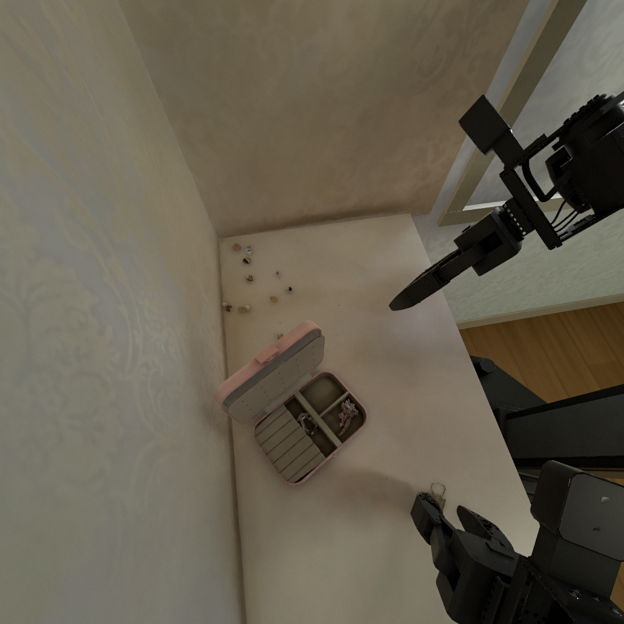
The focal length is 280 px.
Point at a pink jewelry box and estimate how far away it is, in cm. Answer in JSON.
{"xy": [287, 395], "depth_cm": 42.8}
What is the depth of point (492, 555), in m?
0.24
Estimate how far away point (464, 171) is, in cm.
54.2
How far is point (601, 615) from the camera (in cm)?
16.1
